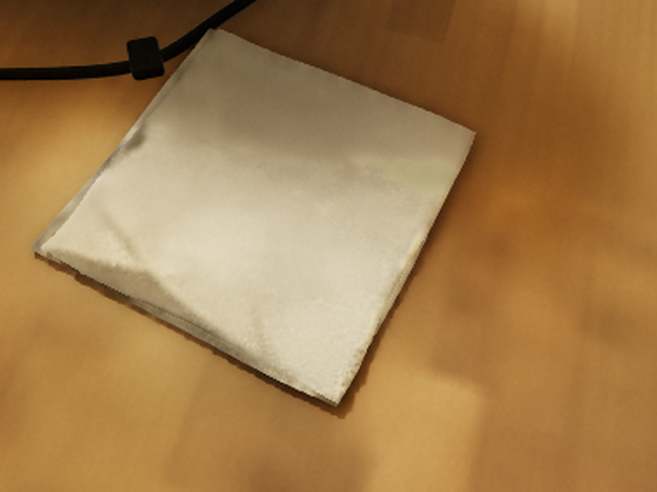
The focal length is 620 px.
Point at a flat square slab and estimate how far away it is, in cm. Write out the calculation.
Location: (216, 218)
Edge pixels: (132, 127), (408, 273)
Apparent span = √((408 − 132)² + (273 − 127)²) = 312 px
True span ≈ 24.9 cm
Distance = focal length × true span ÷ apparent span = 620 × 24.9 ÷ 312 = 49.5 cm
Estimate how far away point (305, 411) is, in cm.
41.3
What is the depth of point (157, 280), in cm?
43.7
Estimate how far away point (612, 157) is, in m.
0.509
